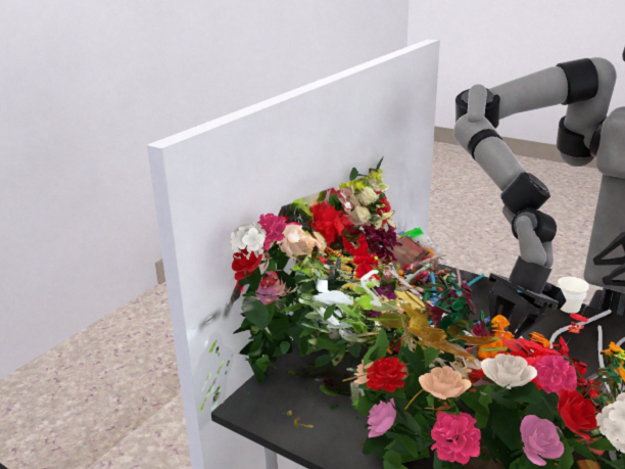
Looking at this photo, is pixel [619, 411] farther from the camera than pixel [359, 216]?

no

Determine whether pixel [254, 368] is positioned farther from the camera than pixel [612, 180].

no

camera distance: pixel [569, 383] less than pixel [527, 270]?

yes

Measure pixel [619, 411] to pixel [345, 340], straight line. Measure in mm.

409

Pixel [345, 340] — depth in mm?

1012

Straight-line distance, pixel [612, 180] to pixel [569, 383] in mm?

759

